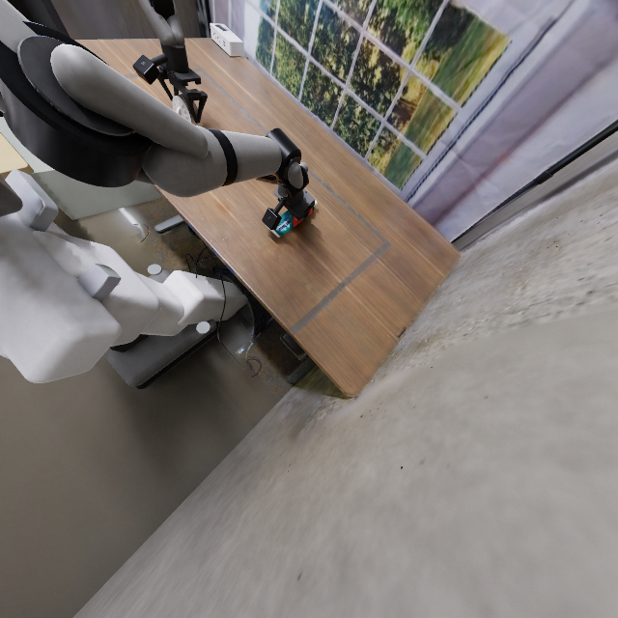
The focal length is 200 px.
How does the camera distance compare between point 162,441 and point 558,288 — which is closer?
point 558,288

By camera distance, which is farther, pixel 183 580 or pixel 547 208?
pixel 547 208

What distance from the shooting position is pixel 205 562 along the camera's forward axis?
0.396 metres

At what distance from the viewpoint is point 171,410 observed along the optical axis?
3.535 feet

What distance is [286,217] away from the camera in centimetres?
61.2

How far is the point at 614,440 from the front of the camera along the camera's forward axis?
13.8 cm

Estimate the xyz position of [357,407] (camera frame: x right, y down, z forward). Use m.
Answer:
(0.109, 0.219, 0.443)

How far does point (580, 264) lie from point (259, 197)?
719 mm

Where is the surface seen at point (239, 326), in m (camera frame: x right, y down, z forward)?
(-0.462, 0.120, 1.327)

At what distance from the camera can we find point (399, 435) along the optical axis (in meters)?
0.288

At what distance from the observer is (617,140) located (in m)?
0.566

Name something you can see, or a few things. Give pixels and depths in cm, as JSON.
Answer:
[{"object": "white box", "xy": [218, 33], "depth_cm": 86.0}]

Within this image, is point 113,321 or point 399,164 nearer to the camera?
point 113,321

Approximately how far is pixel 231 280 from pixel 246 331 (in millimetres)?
384

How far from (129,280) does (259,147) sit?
1.970 feet

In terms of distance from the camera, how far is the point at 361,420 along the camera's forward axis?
389 millimetres

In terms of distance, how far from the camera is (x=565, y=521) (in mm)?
127

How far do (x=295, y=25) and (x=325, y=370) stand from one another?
1.240 m
